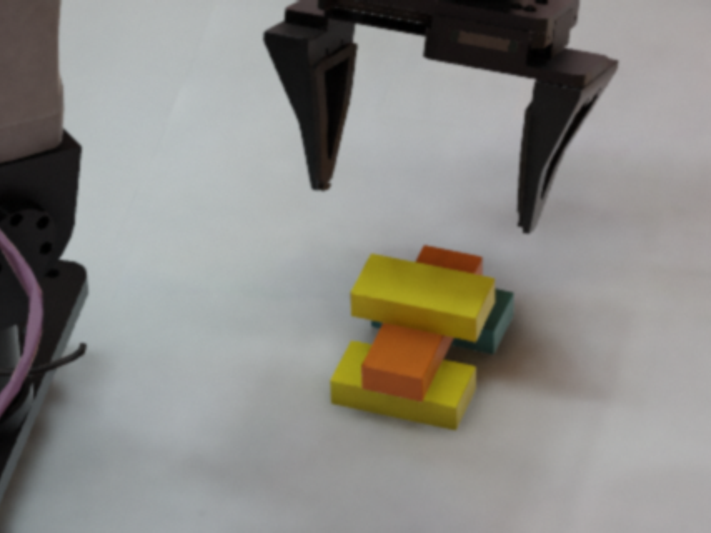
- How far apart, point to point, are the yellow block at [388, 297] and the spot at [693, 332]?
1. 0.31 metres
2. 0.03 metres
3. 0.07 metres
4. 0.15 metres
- 4. 0.15 metres
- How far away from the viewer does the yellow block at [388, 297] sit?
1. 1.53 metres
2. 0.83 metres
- 1. 1.53 metres
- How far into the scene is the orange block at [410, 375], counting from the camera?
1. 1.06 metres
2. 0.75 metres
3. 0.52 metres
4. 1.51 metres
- 4. 1.51 metres
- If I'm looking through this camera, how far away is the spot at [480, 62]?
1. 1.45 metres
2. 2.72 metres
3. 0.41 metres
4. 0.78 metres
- 1. 1.45 metres
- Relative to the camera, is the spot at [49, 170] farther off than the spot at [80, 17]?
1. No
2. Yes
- 1. No
